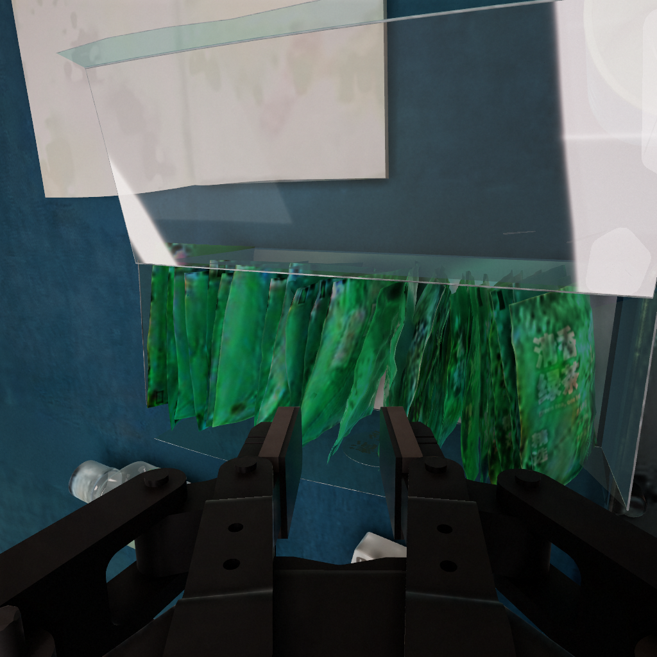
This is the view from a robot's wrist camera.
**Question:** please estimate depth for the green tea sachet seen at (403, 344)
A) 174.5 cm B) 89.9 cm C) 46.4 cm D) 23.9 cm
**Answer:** D

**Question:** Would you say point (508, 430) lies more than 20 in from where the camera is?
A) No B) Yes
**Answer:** A

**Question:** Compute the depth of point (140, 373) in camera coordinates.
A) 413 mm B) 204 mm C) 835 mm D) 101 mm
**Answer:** A

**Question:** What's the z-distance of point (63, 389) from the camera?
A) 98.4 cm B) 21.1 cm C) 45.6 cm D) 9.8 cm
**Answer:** C

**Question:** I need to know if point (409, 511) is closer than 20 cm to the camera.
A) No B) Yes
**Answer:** B

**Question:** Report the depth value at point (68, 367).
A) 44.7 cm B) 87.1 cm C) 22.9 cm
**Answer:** A

